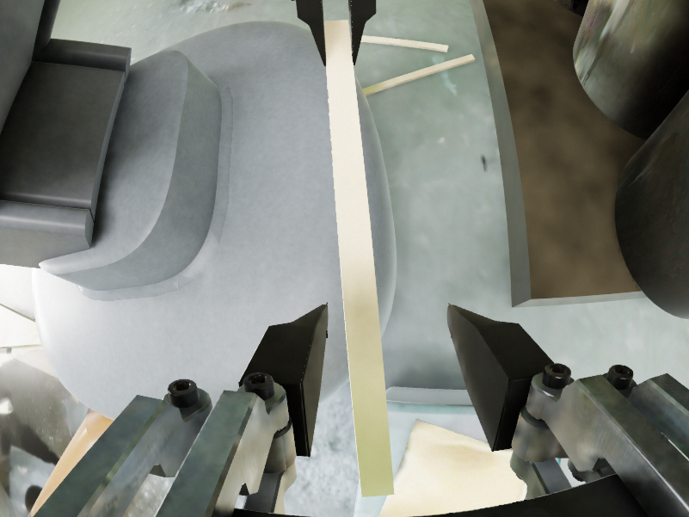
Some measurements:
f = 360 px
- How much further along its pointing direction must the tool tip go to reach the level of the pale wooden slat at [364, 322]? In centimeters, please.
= 2.5
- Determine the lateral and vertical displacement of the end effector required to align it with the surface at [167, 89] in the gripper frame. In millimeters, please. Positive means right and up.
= [-191, 129]
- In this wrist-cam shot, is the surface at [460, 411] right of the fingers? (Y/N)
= Y
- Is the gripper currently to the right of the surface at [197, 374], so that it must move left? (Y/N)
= Y
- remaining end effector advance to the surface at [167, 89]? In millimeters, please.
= 191
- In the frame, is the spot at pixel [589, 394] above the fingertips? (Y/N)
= N
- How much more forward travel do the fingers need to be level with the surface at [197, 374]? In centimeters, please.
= 14.2
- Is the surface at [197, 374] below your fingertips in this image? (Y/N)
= Y
